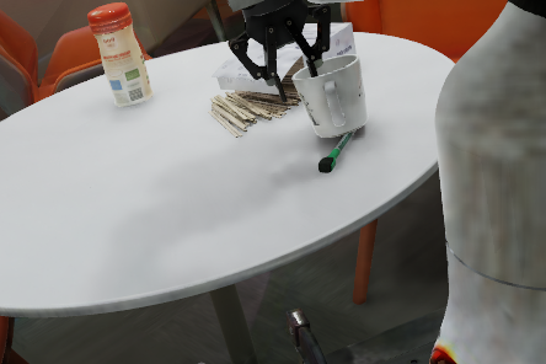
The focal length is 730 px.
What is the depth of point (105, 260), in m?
0.875
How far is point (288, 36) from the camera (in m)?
0.942
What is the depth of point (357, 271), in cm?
187.4
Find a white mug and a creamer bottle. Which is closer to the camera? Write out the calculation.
White mug: at (328, 106), depth ≈ 97.0 cm
Creamer bottle: at (121, 49), depth ≈ 128.1 cm
Compare the depths: 97.0 < 128.1
Closer to the camera: white mug
